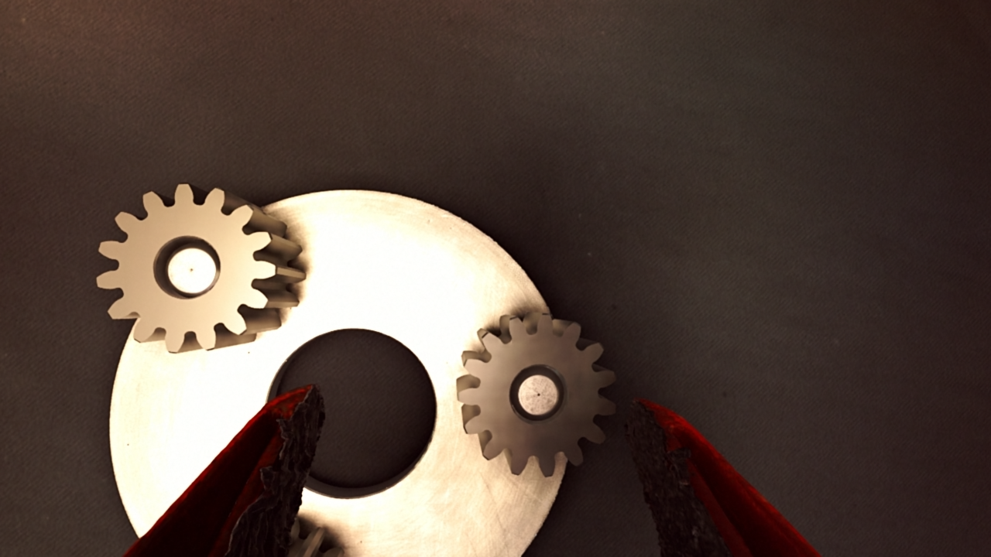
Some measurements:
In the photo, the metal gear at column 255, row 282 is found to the left of the gripper.
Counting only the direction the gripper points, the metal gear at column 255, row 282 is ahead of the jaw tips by 3.3 centimetres.
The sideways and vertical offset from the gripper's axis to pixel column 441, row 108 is 1.0 centimetres to the left and 5.7 centimetres up.
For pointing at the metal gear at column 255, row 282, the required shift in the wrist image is up.
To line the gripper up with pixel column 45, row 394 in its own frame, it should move 13.1 centimetres to the left and 2.2 centimetres down.
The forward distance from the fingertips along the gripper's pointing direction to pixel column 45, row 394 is 4.5 centimetres.
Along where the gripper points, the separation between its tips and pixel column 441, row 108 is 9.0 centimetres.
